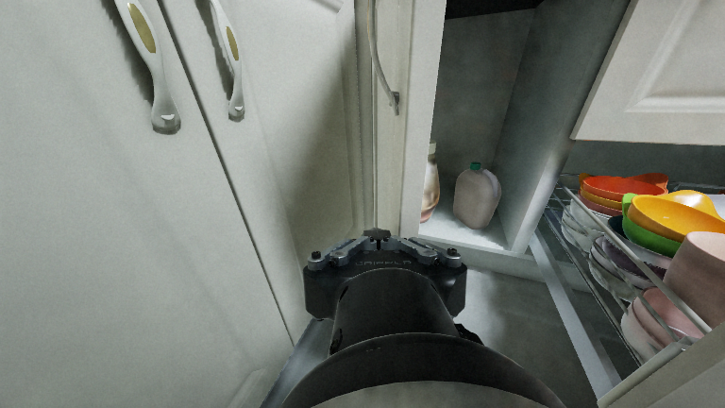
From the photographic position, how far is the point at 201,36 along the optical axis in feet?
0.578

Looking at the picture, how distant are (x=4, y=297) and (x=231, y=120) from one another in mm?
177

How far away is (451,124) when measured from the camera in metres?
0.910

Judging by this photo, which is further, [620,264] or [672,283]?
[620,264]

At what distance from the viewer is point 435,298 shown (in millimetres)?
79

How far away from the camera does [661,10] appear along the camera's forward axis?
29.2 cm

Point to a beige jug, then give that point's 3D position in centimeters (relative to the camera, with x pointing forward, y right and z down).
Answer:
[475, 201], at (59.9, 32.0, -0.7)

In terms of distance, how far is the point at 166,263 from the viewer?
0.593ft

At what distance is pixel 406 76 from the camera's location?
134 mm

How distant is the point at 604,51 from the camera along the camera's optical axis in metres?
0.342

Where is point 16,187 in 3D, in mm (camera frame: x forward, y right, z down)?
(111, -182, -9)

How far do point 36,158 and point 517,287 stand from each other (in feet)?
2.730

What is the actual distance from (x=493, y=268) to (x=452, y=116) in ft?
2.034

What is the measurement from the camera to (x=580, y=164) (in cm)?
82.0

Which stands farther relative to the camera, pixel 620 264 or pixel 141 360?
pixel 620 264

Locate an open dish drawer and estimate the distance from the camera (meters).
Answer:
(684, 371), 0.182 meters

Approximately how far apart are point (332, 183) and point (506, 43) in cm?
81.6

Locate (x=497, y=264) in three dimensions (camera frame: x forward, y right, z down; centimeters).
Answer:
(64.0, 40.8, 18.5)

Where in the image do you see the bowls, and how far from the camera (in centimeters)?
(635, 333), 26.9 centimeters

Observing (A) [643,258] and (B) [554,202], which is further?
(B) [554,202]
